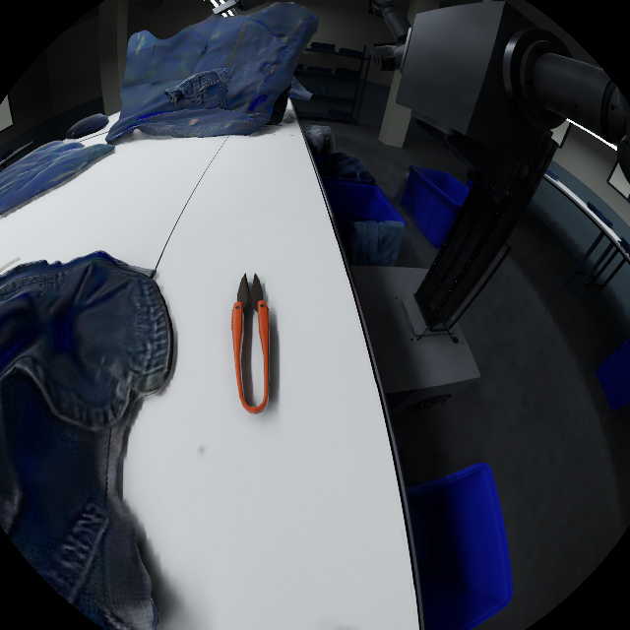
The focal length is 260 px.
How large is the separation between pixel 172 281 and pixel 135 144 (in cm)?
57.8

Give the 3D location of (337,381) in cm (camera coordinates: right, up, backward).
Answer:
(1.3, -4.0, -15.4)

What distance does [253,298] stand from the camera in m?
0.178

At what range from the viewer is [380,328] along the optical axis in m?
0.856

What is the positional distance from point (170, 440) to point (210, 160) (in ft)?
1.330

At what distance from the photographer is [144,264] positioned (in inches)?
7.62

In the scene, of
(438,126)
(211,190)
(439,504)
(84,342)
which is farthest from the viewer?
(439,504)

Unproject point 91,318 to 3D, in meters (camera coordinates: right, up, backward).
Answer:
(-0.152, -0.002, -0.131)

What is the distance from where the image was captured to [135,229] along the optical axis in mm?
223

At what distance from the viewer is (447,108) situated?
291 millimetres

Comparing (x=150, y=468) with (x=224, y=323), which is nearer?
(x=150, y=468)

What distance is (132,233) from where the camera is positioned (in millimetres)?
219

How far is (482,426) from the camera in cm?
98.1

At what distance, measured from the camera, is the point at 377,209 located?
1.372 meters

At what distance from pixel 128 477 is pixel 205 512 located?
4.8 cm

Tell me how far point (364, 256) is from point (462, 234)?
55.1cm

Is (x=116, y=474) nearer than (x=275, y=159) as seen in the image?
Yes
